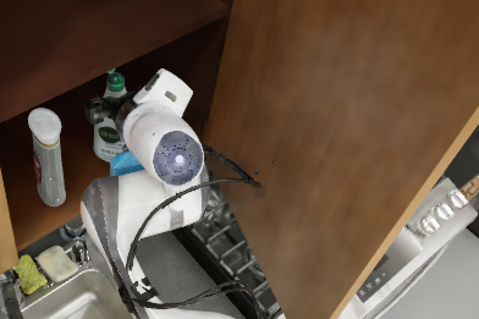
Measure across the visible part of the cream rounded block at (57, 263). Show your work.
Actual size ≈ 7.2 cm
Endpoints: (46, 273), (67, 255)
Apparent size = sqrt((67 - 46)^2 + (273 - 255)^2) = 28 px
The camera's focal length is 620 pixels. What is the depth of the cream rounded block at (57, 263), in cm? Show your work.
Depth = focal length * actual size / apparent size = 620 * 7.2 / 28 = 159.4 cm
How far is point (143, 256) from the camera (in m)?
1.703
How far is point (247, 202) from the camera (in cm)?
113.8
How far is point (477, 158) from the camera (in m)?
2.032
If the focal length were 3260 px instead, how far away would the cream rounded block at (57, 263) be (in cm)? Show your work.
Depth = focal length * actual size / apparent size = 3260 * 7.2 / 28 = 838.3 cm
